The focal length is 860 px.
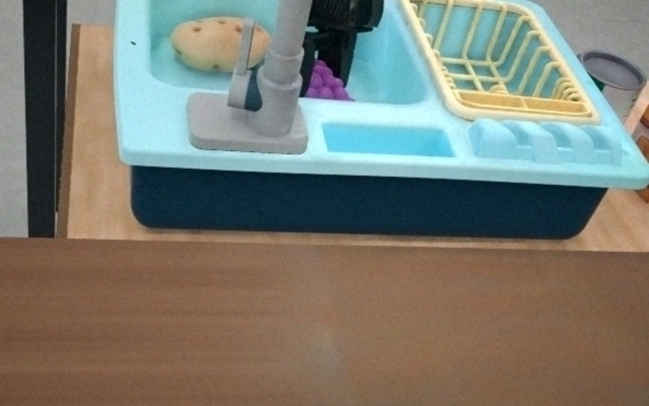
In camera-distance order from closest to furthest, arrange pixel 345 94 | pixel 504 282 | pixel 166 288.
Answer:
pixel 166 288 → pixel 504 282 → pixel 345 94

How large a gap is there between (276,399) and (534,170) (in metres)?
0.290

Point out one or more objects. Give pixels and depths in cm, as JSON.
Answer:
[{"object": "yellow dish rack", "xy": [462, 105], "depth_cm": 63.8}, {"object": "gray faucet", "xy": [274, 115], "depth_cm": 54.1}]

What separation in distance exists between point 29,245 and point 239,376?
0.425 ft

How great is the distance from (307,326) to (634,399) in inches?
6.81

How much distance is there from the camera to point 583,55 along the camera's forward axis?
81.3cm

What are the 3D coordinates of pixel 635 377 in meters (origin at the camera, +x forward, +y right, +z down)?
(0.455, 0.165, 0.092)

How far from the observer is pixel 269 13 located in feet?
2.433

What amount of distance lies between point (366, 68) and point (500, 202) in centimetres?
21.0

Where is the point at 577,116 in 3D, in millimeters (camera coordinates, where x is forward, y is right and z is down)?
(658, 194, -66)

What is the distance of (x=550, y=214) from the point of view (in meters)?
0.643

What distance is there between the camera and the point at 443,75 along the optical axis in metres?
0.659

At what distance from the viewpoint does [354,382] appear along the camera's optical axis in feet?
1.357

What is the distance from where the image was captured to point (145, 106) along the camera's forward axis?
1.851 feet

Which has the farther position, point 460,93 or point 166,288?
point 460,93

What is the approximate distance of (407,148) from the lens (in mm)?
623

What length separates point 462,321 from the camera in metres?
0.459

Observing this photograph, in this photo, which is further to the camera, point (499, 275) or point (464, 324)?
point (499, 275)
